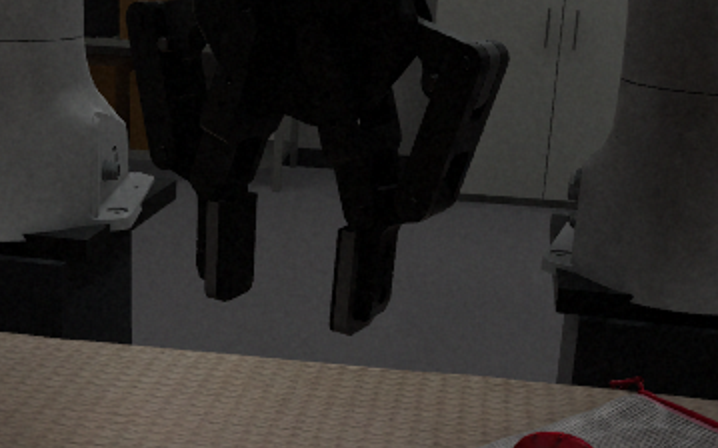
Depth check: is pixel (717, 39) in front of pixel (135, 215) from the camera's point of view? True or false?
True.

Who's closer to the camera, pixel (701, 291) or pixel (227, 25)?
Pixel (227, 25).

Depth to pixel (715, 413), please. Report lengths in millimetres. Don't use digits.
Five hundred fifty-nine millimetres.

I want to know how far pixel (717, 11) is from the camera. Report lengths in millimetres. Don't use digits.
Six hundred forty-nine millimetres.

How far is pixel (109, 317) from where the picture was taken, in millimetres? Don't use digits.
Eight hundred forty-six millimetres.

